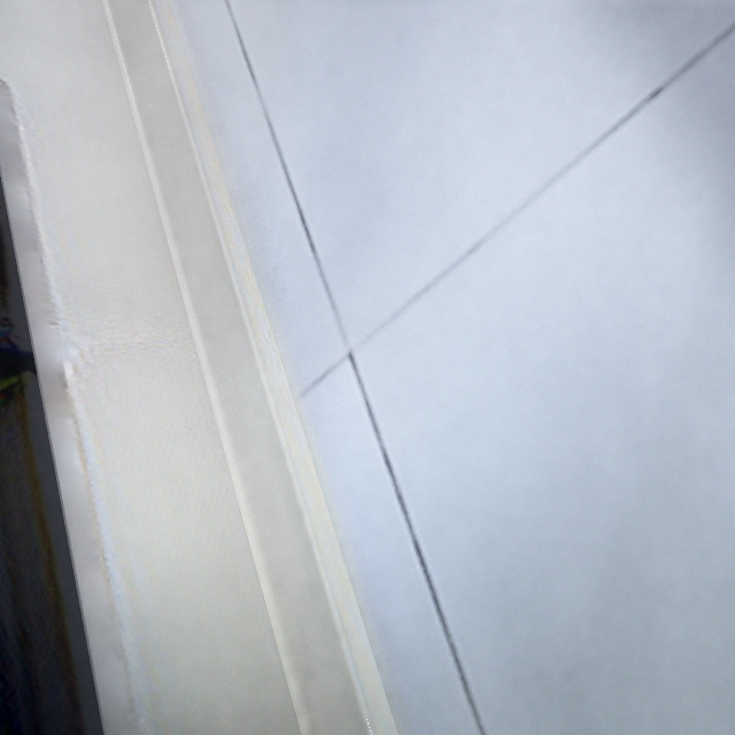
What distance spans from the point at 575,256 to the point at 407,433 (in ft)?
0.397

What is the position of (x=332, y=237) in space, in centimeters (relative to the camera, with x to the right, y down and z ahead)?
(-1.9, -7.0, 46.1)

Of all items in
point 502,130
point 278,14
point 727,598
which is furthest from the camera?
point 278,14

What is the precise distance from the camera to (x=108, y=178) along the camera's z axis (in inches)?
21.45

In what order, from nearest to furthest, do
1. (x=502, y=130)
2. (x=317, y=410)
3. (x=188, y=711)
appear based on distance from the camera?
1. (x=502, y=130)
2. (x=188, y=711)
3. (x=317, y=410)

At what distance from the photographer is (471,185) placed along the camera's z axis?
0.390 m

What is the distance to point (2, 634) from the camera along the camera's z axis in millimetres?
361

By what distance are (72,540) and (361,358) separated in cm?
16.5

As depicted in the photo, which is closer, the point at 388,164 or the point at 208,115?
the point at 388,164

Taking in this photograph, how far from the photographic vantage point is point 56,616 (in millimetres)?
379

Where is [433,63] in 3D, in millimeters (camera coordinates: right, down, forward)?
(32, -145, 410)

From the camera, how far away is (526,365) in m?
0.364

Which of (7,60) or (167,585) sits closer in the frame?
(167,585)

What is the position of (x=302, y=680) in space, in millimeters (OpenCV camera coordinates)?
(-33, 160, 440)

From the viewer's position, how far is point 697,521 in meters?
0.306

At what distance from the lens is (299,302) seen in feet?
1.576

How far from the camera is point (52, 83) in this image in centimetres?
55.7

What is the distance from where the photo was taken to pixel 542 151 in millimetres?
362

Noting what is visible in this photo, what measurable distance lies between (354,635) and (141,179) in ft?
1.061

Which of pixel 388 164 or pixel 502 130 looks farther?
pixel 388 164

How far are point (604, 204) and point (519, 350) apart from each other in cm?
7.0

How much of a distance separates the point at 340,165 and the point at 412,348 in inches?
4.49

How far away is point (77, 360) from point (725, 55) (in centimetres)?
34.1
